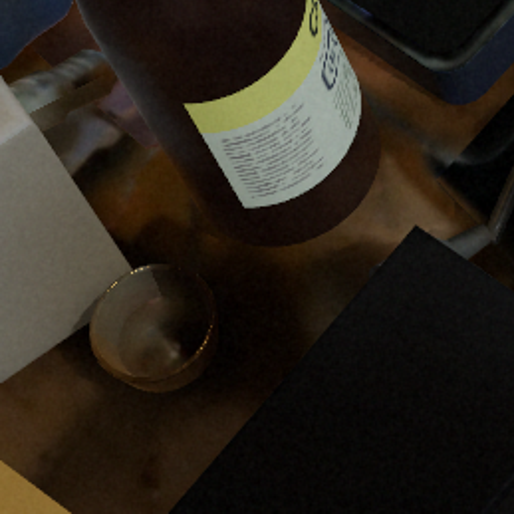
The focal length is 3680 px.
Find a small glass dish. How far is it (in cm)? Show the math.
Location: (169, 334)
Edge pixels: (89, 328), (217, 328)
Span in the image = 217 - 89 = 128 px
Real span ≈ 3.6 cm
Distance = focal length × real span / span in the image = 3680 × 3.6 / 128 = 103.5 cm
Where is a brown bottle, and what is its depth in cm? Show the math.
Location: (255, 112)
Edge pixels: (138, 111), (323, 9)
Span in the image = √((323 - 138)² + (111 - 9)²) = 211 px
Real span ≈ 5.5 cm
Distance = focal length × real span / span in the image = 3680 × 5.5 / 211 = 95.9 cm
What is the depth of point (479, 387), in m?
0.906
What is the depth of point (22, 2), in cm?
102.7
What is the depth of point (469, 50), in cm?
102.0
